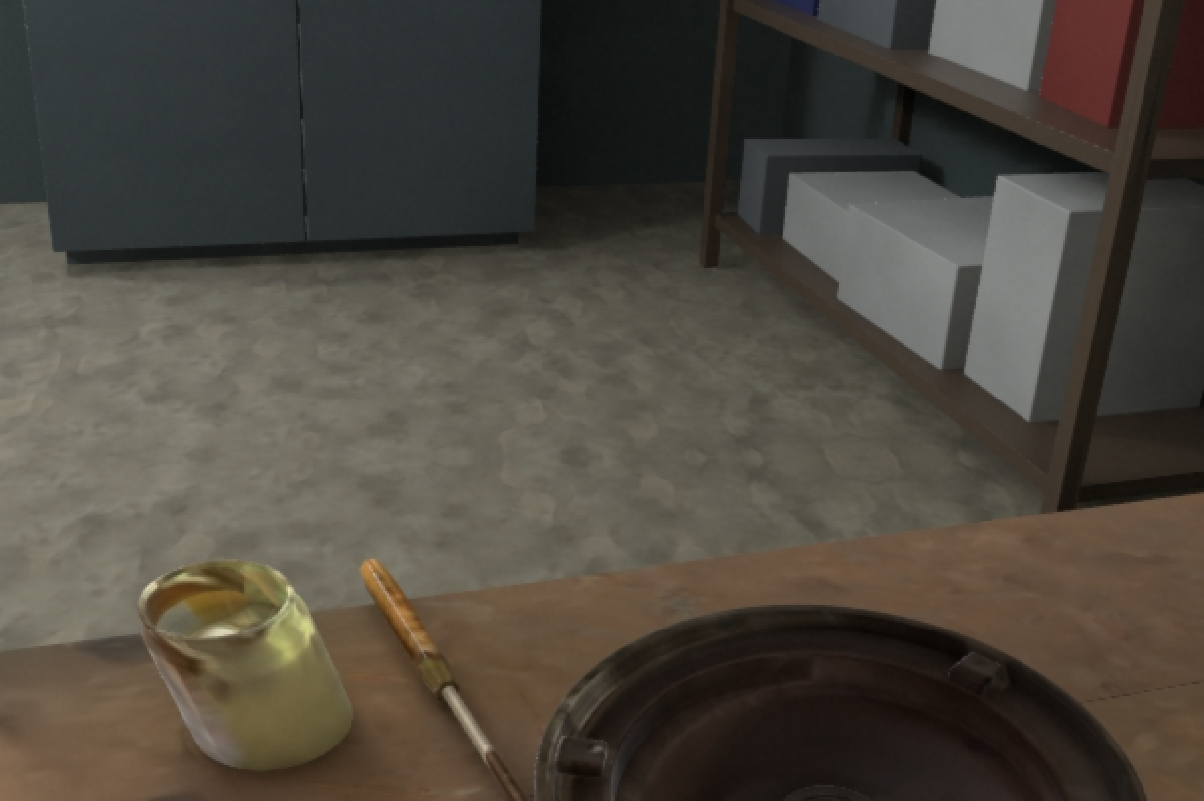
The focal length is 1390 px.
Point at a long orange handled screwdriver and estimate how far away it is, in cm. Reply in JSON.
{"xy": [423, 663], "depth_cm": 62.0}
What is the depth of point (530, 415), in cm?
210.2
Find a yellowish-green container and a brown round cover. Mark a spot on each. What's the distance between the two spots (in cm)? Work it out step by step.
Yellowish-green container: at (292, 706), depth: about 56.1 cm
Brown round cover: at (770, 750), depth: about 57.2 cm
Gap across the image: about 19.5 cm
Depth gap = 57.2 - 56.1 = 1.1 cm
Distance = sqrt(gap across the image^2 + depth gap^2) = sqrt(19.5^2 + 1.1^2) = 19.5 cm
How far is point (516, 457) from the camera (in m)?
1.97
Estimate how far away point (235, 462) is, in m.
1.90
